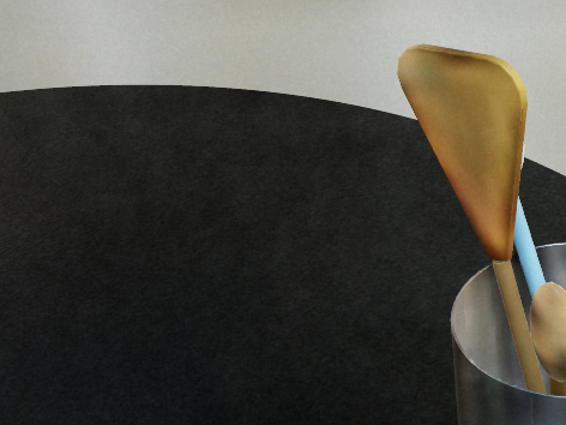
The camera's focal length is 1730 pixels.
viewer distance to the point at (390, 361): 107 cm
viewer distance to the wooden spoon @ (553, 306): 76 cm
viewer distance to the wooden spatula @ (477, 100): 84 cm
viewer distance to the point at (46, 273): 119 cm
